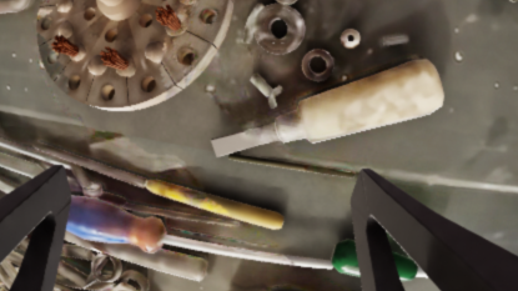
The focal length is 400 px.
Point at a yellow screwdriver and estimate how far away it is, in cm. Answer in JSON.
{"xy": [251, 211], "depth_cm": 26.1}
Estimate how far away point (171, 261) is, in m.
0.28
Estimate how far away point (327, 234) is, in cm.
25.9
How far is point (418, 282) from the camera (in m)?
0.24
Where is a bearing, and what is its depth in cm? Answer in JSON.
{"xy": [281, 44], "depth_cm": 23.2}
